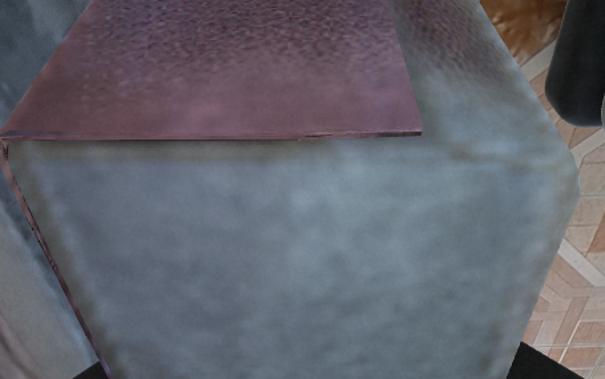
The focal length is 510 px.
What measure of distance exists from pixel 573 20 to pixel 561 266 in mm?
382

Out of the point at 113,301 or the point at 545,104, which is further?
the point at 545,104

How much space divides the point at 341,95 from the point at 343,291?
18 mm

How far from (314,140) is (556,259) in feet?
2.281

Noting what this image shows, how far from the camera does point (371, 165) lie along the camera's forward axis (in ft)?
0.123

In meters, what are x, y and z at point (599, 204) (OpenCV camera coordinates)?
(0.346, 0.017, 0.586)

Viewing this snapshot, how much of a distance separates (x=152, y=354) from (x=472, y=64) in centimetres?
4.3

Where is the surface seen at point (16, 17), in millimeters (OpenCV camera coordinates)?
(-170, -102, 303)

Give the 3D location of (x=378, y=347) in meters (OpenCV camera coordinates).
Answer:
(0.008, 0.016, 0.052)

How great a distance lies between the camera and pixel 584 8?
14.23 inches

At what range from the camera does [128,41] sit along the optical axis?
4.6 centimetres

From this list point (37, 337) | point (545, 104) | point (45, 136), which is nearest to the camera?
point (45, 136)

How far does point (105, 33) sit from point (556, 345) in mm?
859

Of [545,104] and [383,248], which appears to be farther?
[545,104]

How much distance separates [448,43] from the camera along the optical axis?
0.048 meters

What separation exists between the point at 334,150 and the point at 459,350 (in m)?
0.029

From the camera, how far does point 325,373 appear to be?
5.5 centimetres

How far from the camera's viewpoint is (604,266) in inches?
25.72

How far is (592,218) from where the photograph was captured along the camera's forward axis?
0.600 m

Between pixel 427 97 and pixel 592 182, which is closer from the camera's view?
pixel 427 97

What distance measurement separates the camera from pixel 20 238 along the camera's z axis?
30.0cm

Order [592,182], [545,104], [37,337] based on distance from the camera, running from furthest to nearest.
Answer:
[592,182], [545,104], [37,337]

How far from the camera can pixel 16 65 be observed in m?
0.301
